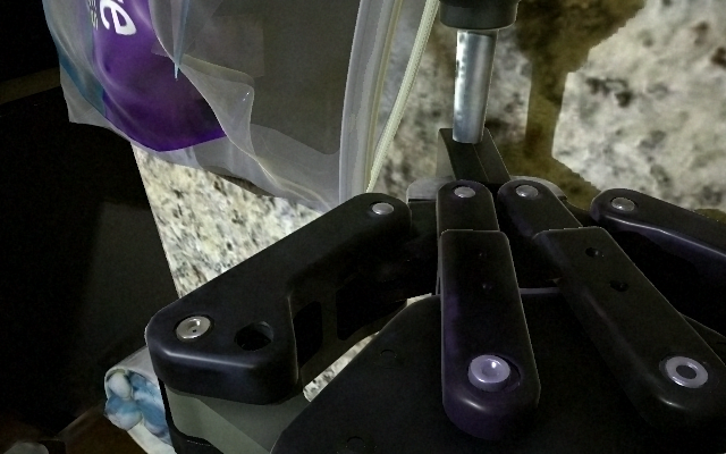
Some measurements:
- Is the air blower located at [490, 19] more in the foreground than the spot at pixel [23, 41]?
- yes
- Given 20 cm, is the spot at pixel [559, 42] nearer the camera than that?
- yes
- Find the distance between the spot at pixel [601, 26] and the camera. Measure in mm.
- roughly 155 mm
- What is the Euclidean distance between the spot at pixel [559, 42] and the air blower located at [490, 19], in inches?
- roughly 1.6 in
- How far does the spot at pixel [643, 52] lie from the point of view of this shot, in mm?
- roughly 153 mm
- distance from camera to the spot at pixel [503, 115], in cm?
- roughly 18.1 cm
